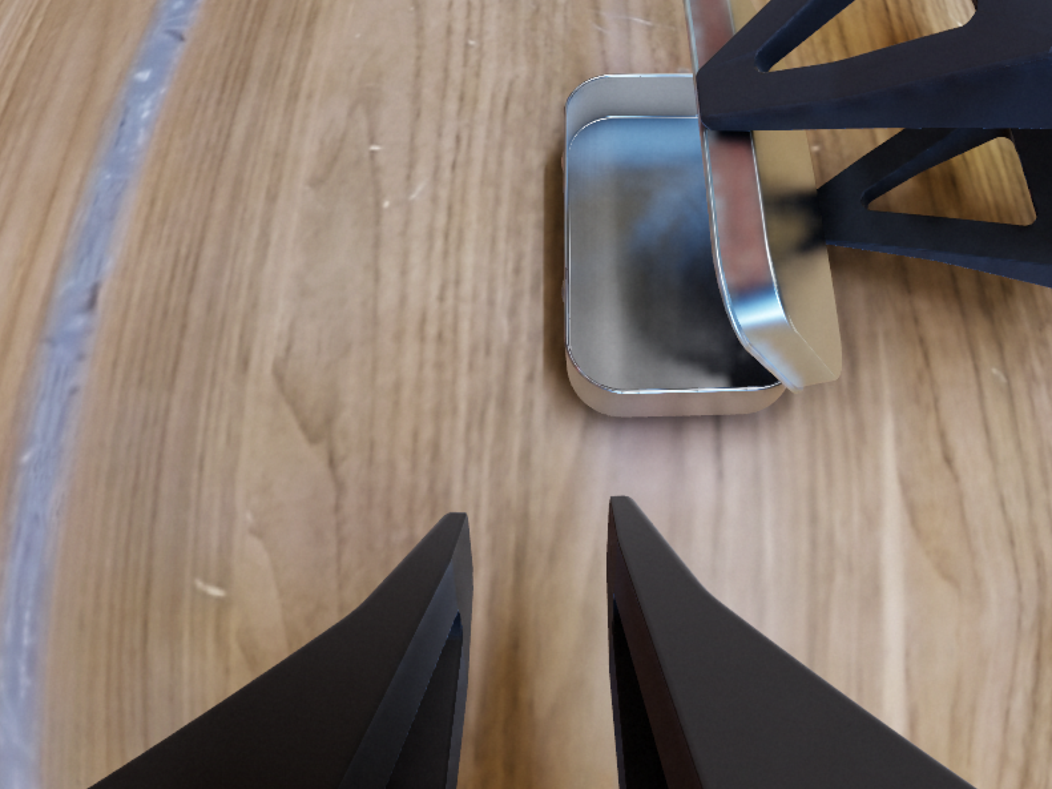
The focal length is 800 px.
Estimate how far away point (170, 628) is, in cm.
18.6
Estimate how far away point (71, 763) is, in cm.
16.9
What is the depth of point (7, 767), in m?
0.166
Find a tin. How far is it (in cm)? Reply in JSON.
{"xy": [701, 240], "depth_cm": 22.1}
